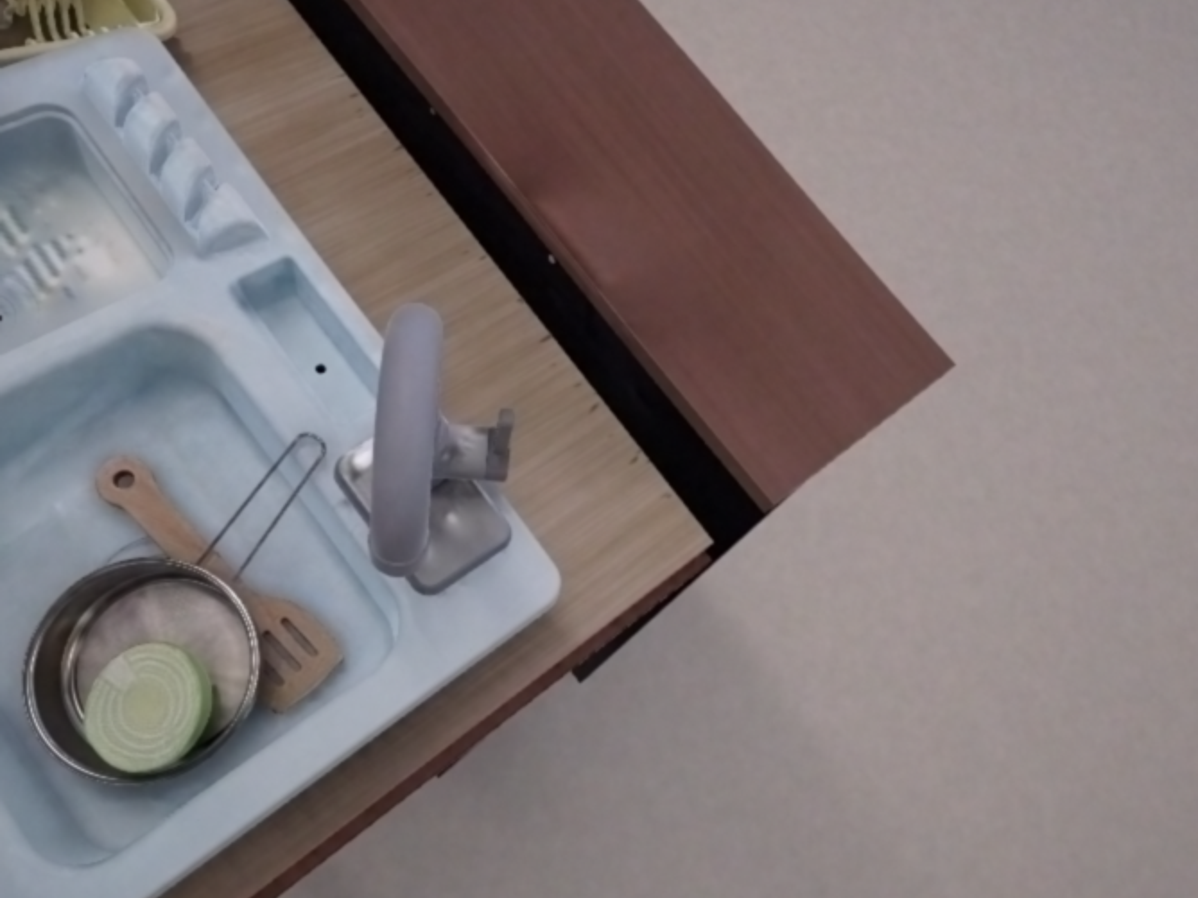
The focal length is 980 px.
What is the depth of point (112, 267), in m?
0.54
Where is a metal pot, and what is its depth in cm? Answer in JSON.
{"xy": [214, 635], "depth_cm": 47.2}
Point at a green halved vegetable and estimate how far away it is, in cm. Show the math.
Position in the image: (158, 701)
Endpoints: (106, 665), (189, 748)
Size in pixels = √((189 − 106)² + (748 − 665)²) = 117 px
True size ≈ 5.4 cm
Depth = focal length × true size ÷ size in pixels = 980 × 5.4 ÷ 117 = 45.2 cm
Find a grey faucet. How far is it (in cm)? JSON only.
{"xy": [400, 414], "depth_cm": 30.0}
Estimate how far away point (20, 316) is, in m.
0.52
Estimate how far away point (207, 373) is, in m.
0.51
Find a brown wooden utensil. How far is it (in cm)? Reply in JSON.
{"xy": [327, 653], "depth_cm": 48.9}
